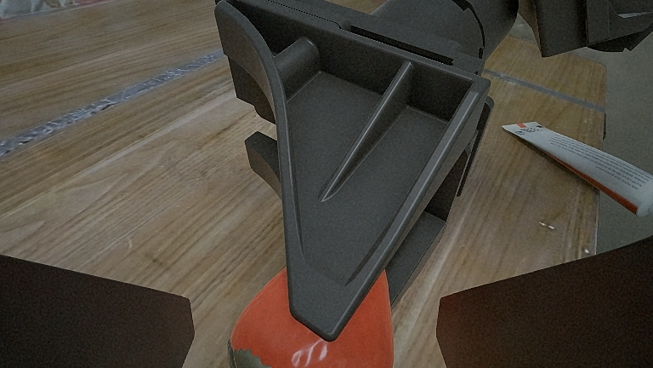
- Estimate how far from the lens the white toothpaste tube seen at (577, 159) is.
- 42.3 cm
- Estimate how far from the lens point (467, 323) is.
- 8.0 cm
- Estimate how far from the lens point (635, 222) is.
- 85.0 cm
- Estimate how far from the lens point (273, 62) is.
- 13.1 cm
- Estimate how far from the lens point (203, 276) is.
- 27.8 cm
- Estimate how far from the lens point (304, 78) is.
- 14.1 cm
